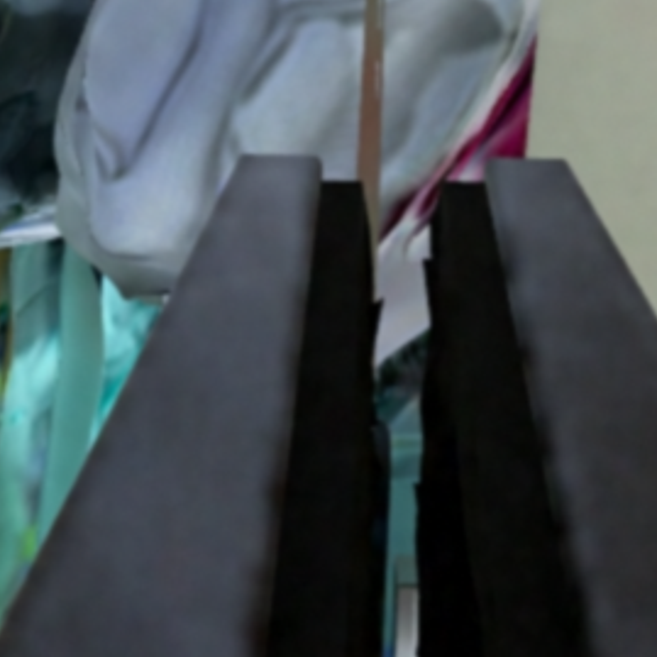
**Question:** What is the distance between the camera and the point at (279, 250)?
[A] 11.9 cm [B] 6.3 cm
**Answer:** B

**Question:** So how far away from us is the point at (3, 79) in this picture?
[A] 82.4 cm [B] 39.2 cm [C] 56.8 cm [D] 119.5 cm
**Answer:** C

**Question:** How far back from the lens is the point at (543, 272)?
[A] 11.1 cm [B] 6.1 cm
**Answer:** B

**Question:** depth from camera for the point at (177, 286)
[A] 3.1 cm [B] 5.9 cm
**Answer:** B

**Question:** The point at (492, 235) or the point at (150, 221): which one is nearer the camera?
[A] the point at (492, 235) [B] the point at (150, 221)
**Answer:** A

